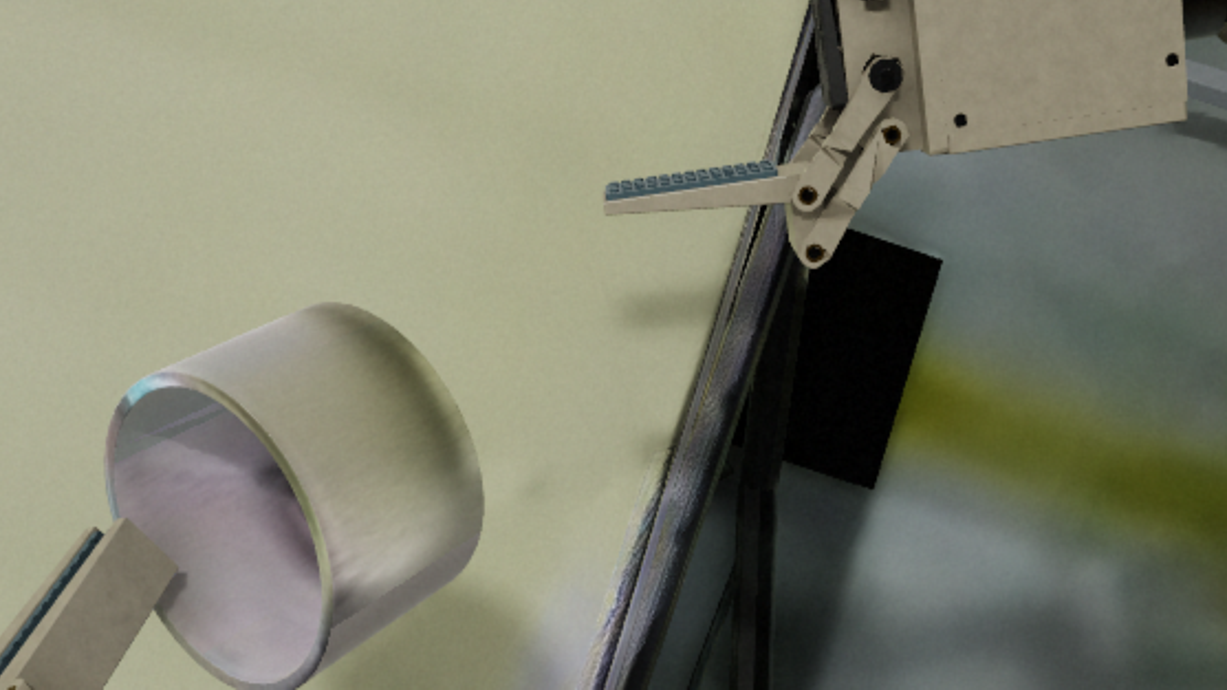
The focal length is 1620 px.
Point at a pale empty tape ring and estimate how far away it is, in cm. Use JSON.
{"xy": [305, 503], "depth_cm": 37.2}
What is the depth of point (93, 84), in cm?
83.9
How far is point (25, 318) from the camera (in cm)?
76.9
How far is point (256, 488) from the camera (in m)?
0.455
